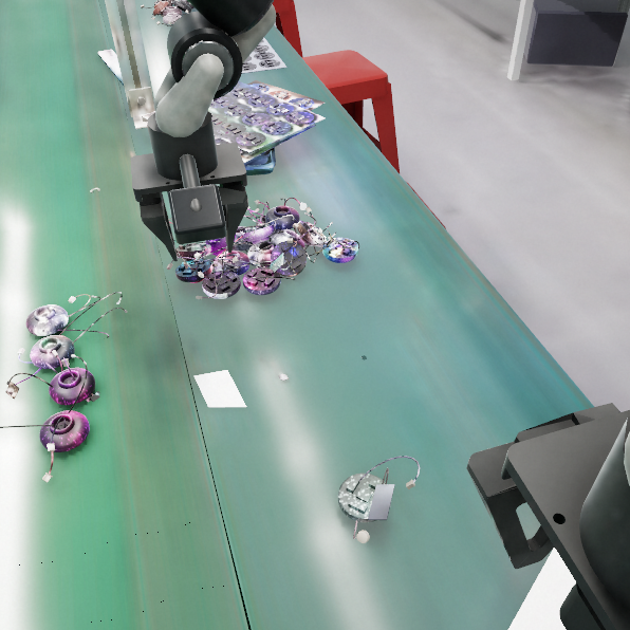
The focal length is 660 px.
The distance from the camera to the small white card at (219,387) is 62.7 centimeters.
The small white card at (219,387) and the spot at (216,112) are 50.9 centimeters apart.
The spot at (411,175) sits 241.0 centimeters from the camera.
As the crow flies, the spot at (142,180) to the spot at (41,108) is 64.9 centimeters.
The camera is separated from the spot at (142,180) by 59.1 centimeters.
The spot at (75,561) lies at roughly 49.8 centimeters from the camera.
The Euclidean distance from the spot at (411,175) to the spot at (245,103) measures 149.8 centimeters.
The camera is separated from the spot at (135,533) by 51.5 centimeters.
